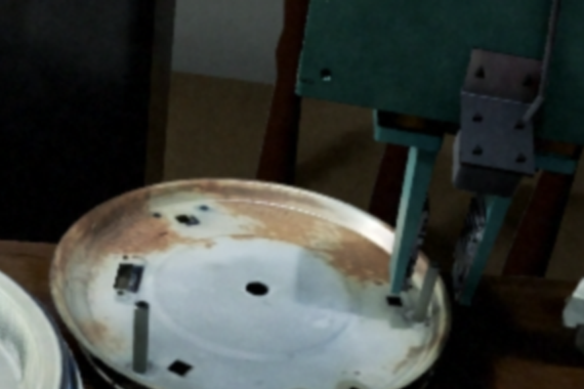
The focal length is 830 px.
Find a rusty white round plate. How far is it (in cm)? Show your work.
Position in the image: (182, 305)
Edges: (51, 270), (450, 327)
Apparent size = √((450 − 51)² + (327 − 270)²) = 403 px
Actual size ≈ 18.4 cm
Distance from the camera = focal length × actual size ÷ apparent size = 830 × 18.4 ÷ 403 = 37.9 cm
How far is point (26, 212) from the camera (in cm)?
54.2
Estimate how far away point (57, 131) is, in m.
0.51
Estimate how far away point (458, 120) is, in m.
0.32
